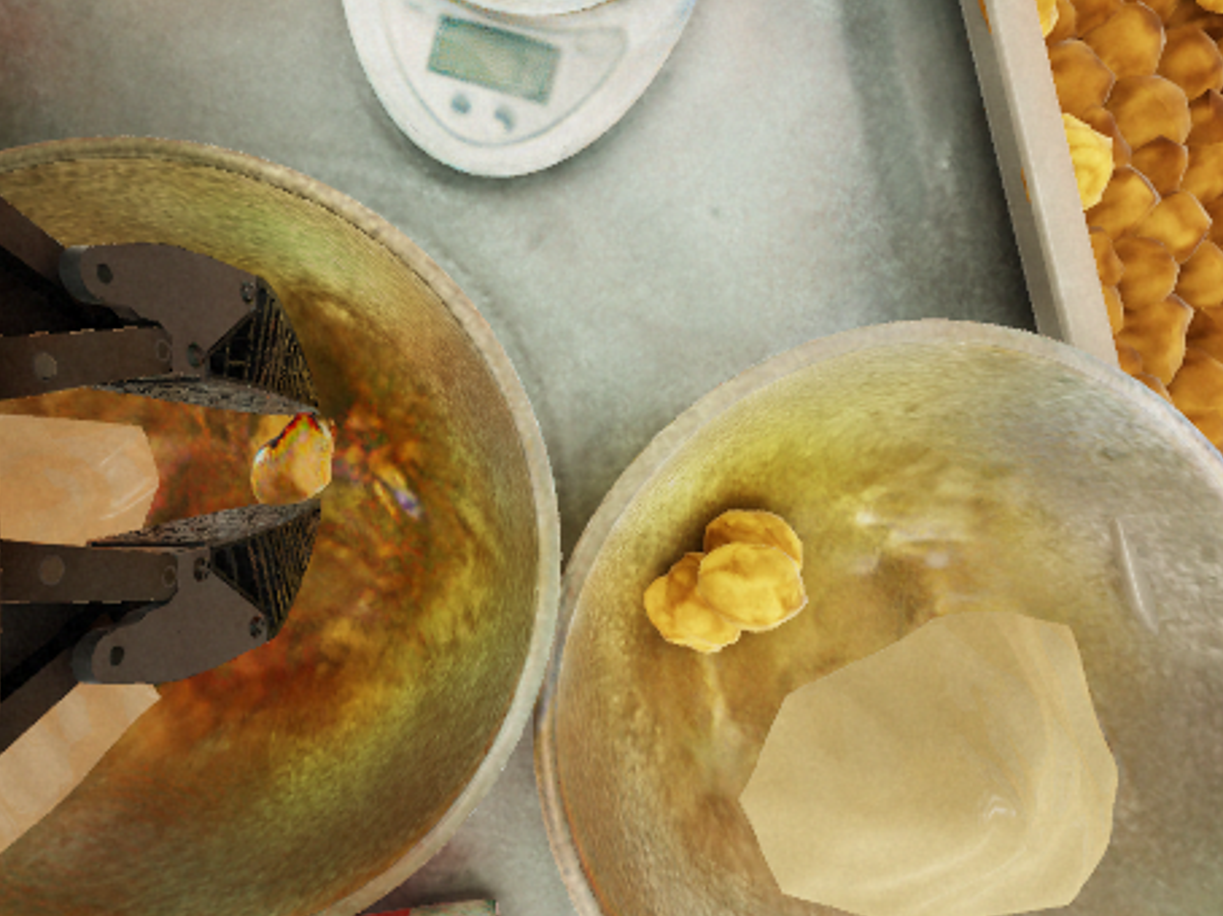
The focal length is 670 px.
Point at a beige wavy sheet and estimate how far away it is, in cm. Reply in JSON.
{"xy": [919, 736], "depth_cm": 16.7}
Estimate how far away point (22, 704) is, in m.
0.094
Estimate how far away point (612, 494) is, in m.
0.163
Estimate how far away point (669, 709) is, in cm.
23.5
